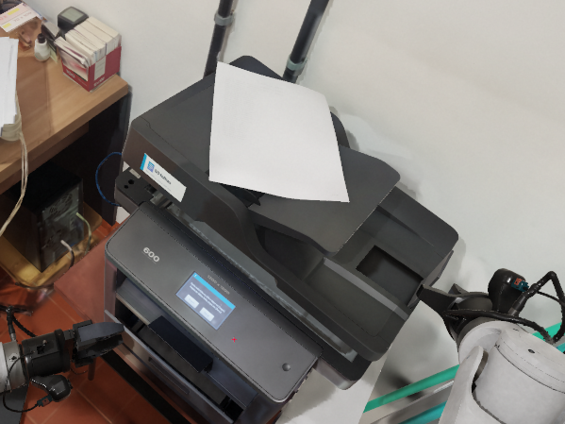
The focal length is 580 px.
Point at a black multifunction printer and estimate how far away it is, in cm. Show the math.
Pixel: (282, 271)
Edges: (127, 136), (372, 361)
Size in pixels = √((372 − 127)² + (361 − 136)²) = 333 px
Physical size ≈ 47.4 cm
Distance = focal length × physical size ÷ size in pixels = 580 × 47.4 ÷ 333 = 82.6 cm
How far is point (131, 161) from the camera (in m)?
0.902
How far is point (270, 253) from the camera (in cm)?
86.7
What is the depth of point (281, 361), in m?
0.855
